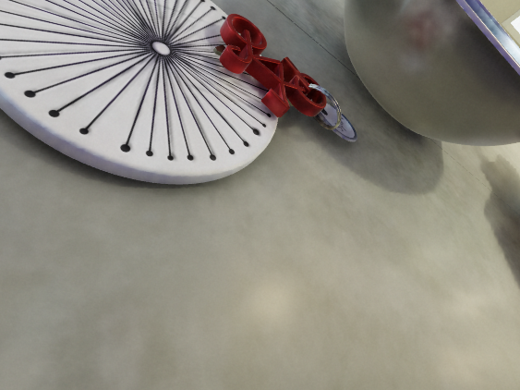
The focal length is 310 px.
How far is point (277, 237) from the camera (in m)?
0.110
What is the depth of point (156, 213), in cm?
8.9
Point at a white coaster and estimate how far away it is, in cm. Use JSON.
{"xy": [88, 16], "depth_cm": 9.8}
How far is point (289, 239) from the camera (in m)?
0.112
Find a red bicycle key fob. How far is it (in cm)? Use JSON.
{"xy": [278, 101], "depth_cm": 12.3}
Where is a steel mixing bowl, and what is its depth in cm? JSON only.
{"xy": [421, 18], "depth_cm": 15.1}
